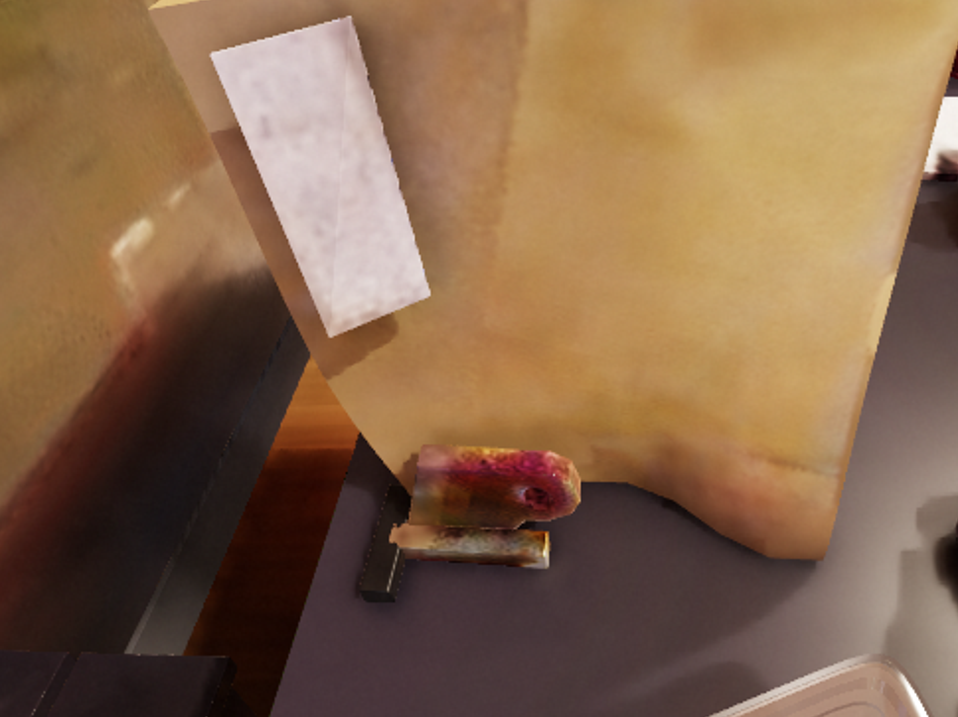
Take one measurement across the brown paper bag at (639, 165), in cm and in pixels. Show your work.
Real size ≈ 23.2 cm
Opposite edges: (187, 87), (912, 212)
Size in pixels = √((912 - 187)² + (212 - 87)²) = 736 px
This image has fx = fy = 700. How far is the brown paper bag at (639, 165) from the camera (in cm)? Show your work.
Depth = focal length × real size / size in pixels = 700 × 23.2 / 736 = 22.1 cm
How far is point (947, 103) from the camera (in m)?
0.62
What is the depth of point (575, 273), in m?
0.25
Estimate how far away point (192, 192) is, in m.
1.26
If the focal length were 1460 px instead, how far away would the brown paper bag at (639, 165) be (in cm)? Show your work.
Depth = focal length × real size / size in pixels = 1460 × 23.2 / 736 = 46.0 cm
